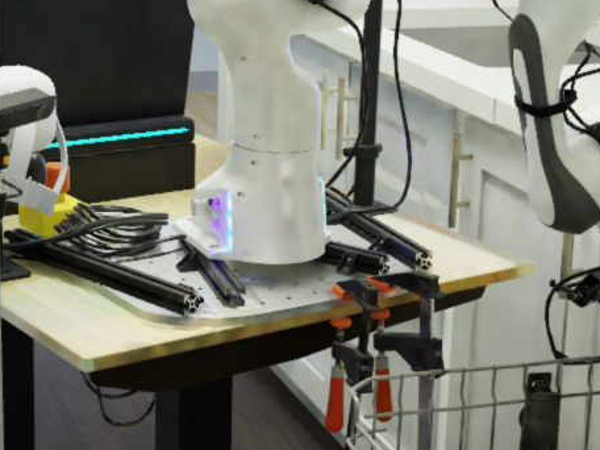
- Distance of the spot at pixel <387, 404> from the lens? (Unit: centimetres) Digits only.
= 204
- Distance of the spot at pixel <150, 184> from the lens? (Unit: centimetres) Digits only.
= 243
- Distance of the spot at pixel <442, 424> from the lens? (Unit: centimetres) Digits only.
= 270
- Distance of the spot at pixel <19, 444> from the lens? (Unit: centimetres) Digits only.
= 247
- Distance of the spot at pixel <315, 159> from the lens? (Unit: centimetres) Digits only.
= 200
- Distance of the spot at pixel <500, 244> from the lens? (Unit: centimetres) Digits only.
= 242
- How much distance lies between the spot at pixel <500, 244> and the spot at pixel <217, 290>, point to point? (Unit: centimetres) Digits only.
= 63
